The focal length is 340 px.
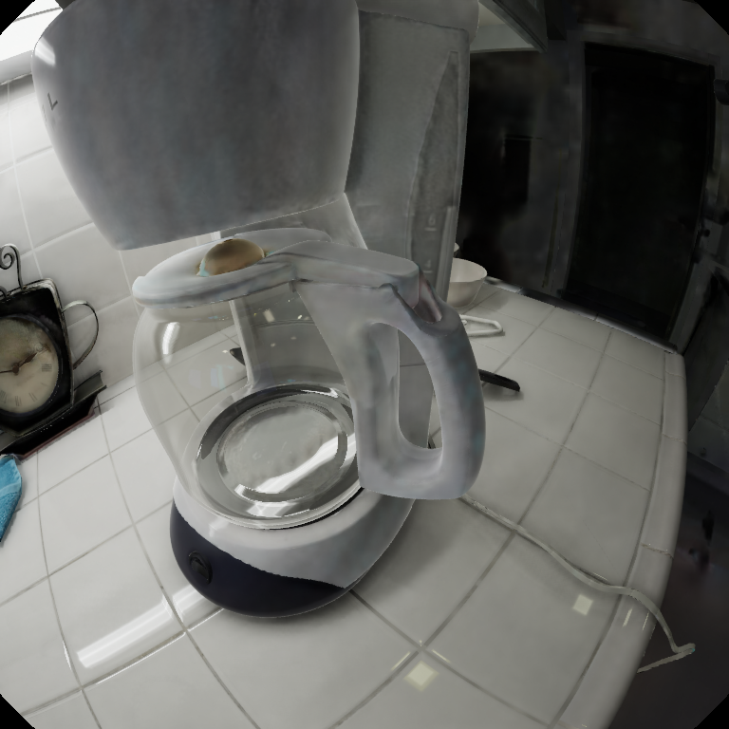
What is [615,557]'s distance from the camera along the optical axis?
0.18 metres

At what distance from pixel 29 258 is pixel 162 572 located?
38.3 centimetres

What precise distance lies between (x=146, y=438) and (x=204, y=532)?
194 mm

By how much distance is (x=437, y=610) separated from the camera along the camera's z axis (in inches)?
6.90

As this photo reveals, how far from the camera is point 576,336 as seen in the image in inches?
17.48

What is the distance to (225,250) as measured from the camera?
0.14m

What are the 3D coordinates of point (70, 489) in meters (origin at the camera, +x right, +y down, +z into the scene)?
(-0.309, 0.131, 0.244)

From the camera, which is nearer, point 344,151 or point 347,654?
point 344,151

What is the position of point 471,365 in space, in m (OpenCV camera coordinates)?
(0.040, 0.001, 0.124)

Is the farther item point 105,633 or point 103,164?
point 105,633

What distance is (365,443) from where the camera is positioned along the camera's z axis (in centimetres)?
16.1

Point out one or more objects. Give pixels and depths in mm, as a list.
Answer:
- clear glass carafe (265, 390): 126 mm

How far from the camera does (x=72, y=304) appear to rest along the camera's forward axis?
0.952 feet

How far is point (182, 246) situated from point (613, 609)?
604mm

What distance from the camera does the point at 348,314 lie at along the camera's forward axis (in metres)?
0.12

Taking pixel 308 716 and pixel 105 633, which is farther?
pixel 105 633

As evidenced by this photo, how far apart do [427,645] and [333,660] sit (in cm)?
5.8

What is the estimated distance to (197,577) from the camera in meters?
0.17
